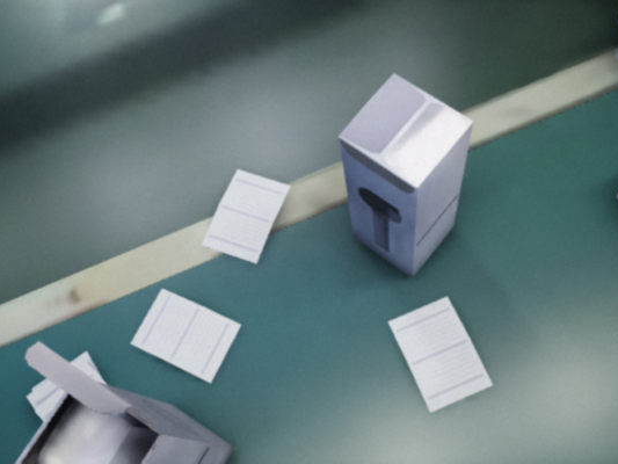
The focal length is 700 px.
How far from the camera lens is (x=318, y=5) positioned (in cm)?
76.0

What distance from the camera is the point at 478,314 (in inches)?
23.93

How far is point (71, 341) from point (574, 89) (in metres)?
0.53

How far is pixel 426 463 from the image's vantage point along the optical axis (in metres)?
0.57

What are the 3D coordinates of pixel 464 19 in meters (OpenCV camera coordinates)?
(0.162, -0.222, 0.731)

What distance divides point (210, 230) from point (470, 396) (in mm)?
279

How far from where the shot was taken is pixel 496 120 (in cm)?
67.9

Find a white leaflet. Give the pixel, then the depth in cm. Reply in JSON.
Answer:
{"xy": [172, 328], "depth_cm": 63.1}

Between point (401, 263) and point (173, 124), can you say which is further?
point (173, 124)

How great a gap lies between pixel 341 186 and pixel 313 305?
121mm

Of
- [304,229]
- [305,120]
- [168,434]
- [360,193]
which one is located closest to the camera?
[168,434]

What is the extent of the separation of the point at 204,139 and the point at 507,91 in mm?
306

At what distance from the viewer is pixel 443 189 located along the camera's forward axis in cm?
52.1

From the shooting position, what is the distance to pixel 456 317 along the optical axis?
60.6 cm

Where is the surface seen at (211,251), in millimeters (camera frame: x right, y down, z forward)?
(-92, 18, 660)

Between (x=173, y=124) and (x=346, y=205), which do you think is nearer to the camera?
(x=346, y=205)

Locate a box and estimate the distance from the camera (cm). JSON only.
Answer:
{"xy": [404, 178], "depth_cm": 46.3}

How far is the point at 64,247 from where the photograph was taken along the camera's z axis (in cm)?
68.2

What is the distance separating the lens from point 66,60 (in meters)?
0.77
